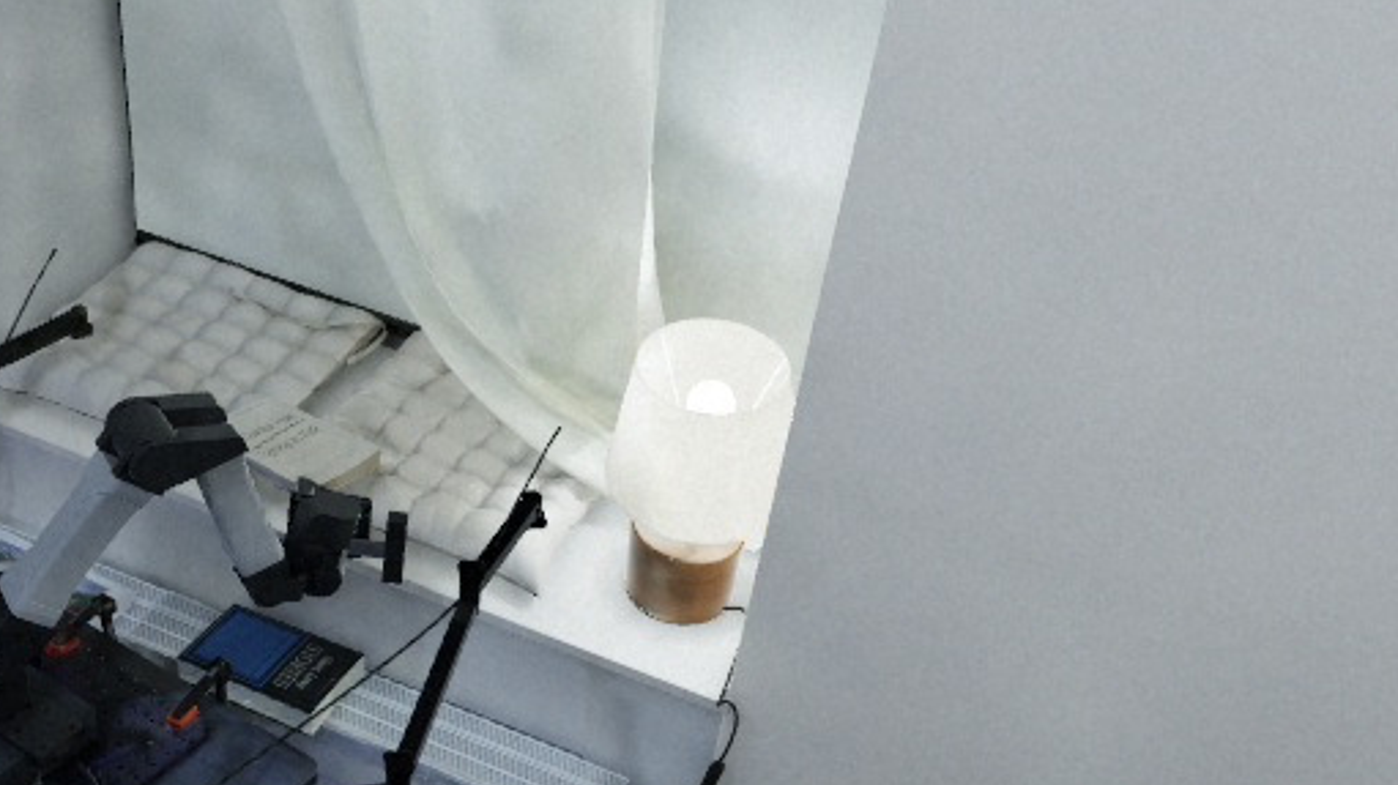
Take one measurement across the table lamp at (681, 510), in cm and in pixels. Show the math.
Actual span ≈ 40.1 cm
Edge pixels: (656, 619), (725, 320)
Apparent span = sqrt((725 - 656)^2 + (619 - 320)^2) = 307 px
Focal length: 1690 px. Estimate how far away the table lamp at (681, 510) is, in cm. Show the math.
Depth = focal length * actual span / apparent span = 1690 * 40.1 / 307 = 220.7 cm
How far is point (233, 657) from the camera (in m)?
2.34
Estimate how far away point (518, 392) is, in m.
2.29
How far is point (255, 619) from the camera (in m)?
2.41
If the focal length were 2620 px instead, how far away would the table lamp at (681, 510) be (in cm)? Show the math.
Depth = focal length * actual span / apparent span = 2620 * 40.1 / 307 = 342.2 cm
